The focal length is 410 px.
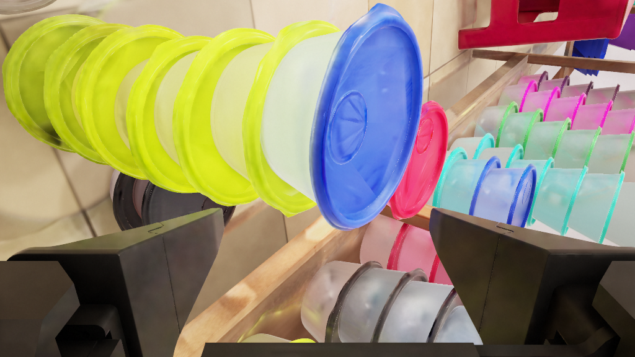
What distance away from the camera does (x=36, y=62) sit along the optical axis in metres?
0.411

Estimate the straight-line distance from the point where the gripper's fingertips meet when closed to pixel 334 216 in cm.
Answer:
7.9

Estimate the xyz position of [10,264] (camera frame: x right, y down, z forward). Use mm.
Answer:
(-68, 19, 91)

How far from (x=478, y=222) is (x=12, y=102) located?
0.450m

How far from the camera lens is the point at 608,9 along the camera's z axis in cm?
115.6

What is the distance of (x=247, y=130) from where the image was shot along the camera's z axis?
25.7 cm

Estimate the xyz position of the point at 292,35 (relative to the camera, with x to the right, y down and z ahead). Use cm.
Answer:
(-1.6, -9.3, 26.7)

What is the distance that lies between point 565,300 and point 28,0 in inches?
18.82

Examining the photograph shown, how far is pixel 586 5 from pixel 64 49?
1334 millimetres

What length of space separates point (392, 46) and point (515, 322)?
0.661 feet

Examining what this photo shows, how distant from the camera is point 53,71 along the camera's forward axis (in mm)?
373

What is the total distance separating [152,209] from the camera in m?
0.492

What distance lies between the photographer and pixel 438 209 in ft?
0.535

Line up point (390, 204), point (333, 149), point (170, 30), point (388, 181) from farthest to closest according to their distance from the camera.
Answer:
1. point (390, 204)
2. point (170, 30)
3. point (388, 181)
4. point (333, 149)

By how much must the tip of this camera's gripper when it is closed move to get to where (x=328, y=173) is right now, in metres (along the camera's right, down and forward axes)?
(0.003, -0.018, 0.072)

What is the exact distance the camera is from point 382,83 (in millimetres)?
271

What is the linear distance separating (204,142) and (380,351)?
26.3cm

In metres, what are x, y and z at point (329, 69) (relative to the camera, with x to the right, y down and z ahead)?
(0.006, -0.057, 0.216)

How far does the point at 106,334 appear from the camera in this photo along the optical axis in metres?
0.100

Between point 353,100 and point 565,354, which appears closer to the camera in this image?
point 565,354

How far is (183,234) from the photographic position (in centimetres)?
13.1

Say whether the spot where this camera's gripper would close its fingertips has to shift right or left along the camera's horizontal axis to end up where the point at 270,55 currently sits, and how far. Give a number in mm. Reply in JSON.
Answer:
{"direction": "left", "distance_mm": 33}

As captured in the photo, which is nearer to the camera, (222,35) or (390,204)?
(222,35)

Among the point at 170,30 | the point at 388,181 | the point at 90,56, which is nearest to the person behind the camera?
the point at 388,181

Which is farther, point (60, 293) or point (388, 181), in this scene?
point (388, 181)

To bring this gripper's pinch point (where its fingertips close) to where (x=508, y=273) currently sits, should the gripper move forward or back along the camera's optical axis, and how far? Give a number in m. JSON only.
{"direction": "back", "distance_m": 0.058}
